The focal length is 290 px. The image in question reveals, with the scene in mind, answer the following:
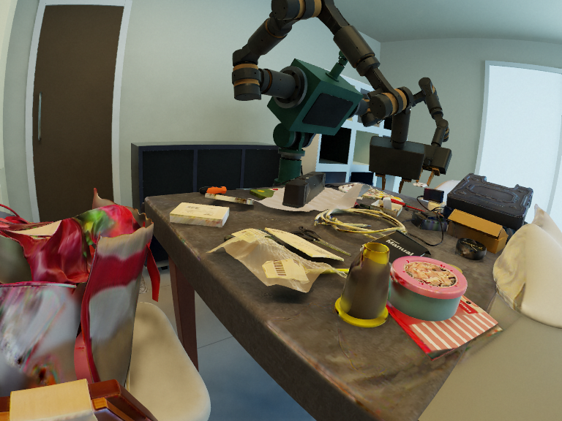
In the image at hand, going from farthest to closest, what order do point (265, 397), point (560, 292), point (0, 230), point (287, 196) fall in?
point (265, 397)
point (287, 196)
point (560, 292)
point (0, 230)

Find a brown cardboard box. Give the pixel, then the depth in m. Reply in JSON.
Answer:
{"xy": [459, 218], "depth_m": 0.612}

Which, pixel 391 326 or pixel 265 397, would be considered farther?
pixel 265 397

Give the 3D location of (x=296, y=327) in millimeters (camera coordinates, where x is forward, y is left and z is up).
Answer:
(294, -17, -126)

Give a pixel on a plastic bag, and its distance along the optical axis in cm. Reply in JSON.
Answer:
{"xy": [276, 261], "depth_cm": 36.4}

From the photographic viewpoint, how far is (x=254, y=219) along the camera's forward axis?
0.629m

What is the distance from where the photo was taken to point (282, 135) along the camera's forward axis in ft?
4.027

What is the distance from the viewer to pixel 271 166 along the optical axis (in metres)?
2.010

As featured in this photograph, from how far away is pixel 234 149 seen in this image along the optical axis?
1799 mm

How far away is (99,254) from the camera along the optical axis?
0.299 meters

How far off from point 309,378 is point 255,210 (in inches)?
19.03

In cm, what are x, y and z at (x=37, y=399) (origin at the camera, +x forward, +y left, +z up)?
(18.2, 26.2, -20.4)

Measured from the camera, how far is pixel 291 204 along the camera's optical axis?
704 mm

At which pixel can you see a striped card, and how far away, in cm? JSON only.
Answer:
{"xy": [471, 316], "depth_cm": 31.2}

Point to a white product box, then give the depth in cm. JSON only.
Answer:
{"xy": [184, 212], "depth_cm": 56.9}

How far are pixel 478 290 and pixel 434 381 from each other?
24.7 centimetres

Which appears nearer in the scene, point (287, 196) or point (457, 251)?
point (457, 251)

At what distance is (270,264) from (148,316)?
0.504 meters

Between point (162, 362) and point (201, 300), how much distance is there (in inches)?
40.41

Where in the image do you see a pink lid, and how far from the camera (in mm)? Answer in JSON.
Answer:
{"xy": [420, 273], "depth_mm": 342}

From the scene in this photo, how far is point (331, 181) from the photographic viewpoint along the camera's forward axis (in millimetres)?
2152

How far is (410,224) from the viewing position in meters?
0.713
